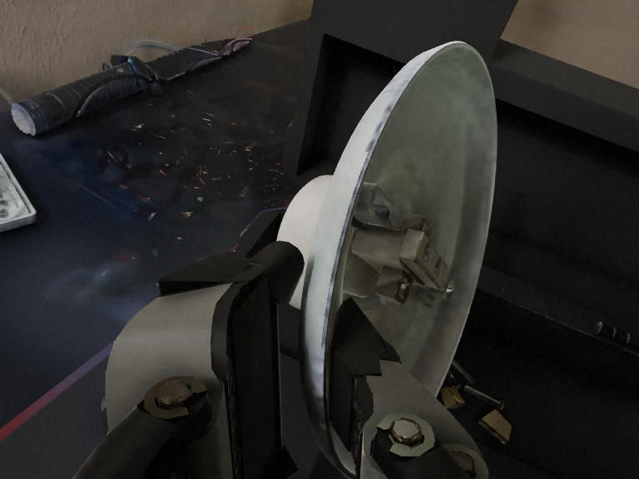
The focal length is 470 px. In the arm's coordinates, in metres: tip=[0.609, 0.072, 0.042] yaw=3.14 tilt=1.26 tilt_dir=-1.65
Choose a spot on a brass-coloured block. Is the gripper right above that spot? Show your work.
Brass-coloured block: pixel (494, 419)
Going straight down, the gripper lands at: (262, 465)
Gap right in the picture ~ 0.128 m
Gap up in the picture ~ 0.043 m
Picture right, in the arm's axes = (cos(yaw), sin(yaw)) = (cos(3.14), sin(3.14)) = (-1.000, 0.002)
Picture up, in the arm's axes = (-sin(yaw), cos(yaw)) = (-0.002, -1.000)
Move = gap right * picture right + gap up * picture up = 0.128 * (-1.000, 0.002) + 0.043 * (-0.002, -1.000) = (-0.128, -0.043) m
Target = tip + move = (0.609, 0.072) + (-0.128, -0.043) = (0.481, 0.029) m
Distance to move = sqrt((-0.128)**2 + (-0.043)**2) = 0.135 m
Lined up (within 0.02 m)? 0.135 >= 0.02, so no
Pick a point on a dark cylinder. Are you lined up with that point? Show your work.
Dark cylinder: pixel (81, 101)
Going straight down, the gripper lands at: (262, 465)
Gap right in the picture ~ -0.164 m
Gap up in the picture ~ 0.269 m
Picture right, in the arm's axes = (cos(yaw), sin(yaw)) = (cos(3.14), sin(3.14)) = (-1.000, 0.002)
Picture up, in the arm's axes = (-sin(yaw), cos(yaw)) = (-0.002, -1.000)
Move = gap right * picture right + gap up * picture up = -0.164 * (-1.000, 0.002) + 0.269 * (-0.002, -1.000) = (0.163, -0.269) m
Target = tip + move = (0.609, 0.072) + (0.163, -0.269) = (0.772, -0.197) m
Distance to move = sqrt(0.163**2 + (-0.269)**2) = 0.315 m
Lined up (within 0.02 m)? 0.315 >= 0.02, so no
